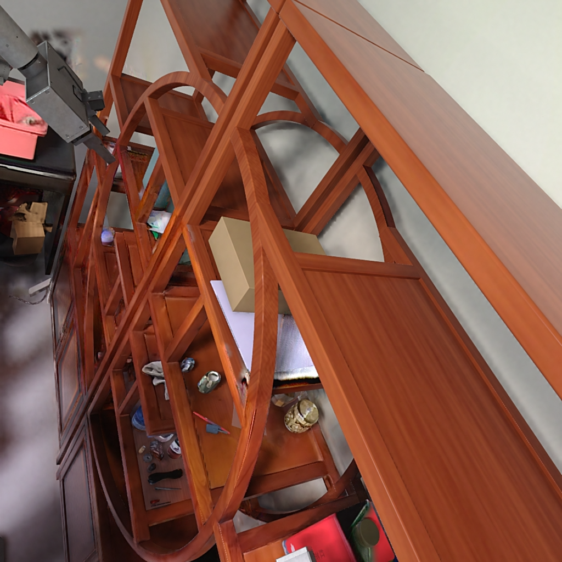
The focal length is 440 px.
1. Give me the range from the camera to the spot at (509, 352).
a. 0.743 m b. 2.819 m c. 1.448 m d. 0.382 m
a.
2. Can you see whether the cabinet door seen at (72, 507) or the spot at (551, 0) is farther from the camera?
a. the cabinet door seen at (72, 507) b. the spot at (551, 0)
a.
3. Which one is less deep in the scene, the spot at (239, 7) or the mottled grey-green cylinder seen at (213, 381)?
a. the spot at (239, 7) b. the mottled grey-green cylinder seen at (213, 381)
b.
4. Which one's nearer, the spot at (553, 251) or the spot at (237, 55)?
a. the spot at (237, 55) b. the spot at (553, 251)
b.
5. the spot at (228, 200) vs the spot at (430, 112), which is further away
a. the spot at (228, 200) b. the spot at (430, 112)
a.
